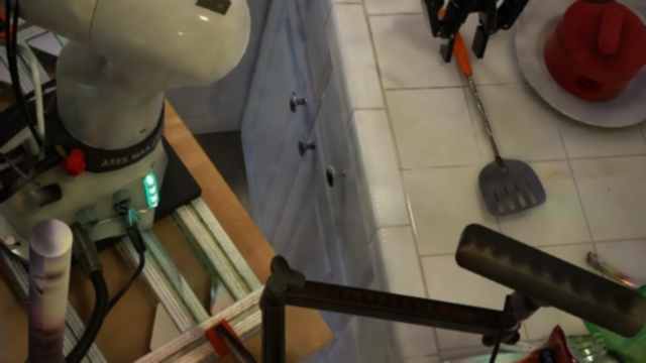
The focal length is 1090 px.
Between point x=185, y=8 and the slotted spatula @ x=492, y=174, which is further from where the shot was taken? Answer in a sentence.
Depth comparison of the slotted spatula @ x=492, y=174 and point x=185, y=8: the farther is the slotted spatula @ x=492, y=174.

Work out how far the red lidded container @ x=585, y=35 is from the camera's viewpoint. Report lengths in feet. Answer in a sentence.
In camera coordinates, the red lidded container @ x=585, y=35 has a depth of 4.4 feet.

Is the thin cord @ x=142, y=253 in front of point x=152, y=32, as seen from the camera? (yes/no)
No

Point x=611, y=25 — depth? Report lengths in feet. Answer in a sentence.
Looking through the camera, point x=611, y=25 is about 4.4 feet away.

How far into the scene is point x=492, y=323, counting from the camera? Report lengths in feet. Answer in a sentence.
The distance from the camera to point x=492, y=323 is 3.4 feet.

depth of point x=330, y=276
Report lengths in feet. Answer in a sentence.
Point x=330, y=276 sits 5.0 feet from the camera.

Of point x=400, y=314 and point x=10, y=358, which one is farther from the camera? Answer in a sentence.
Between point x=10, y=358 and point x=400, y=314, the object deeper in the scene is point x=10, y=358.

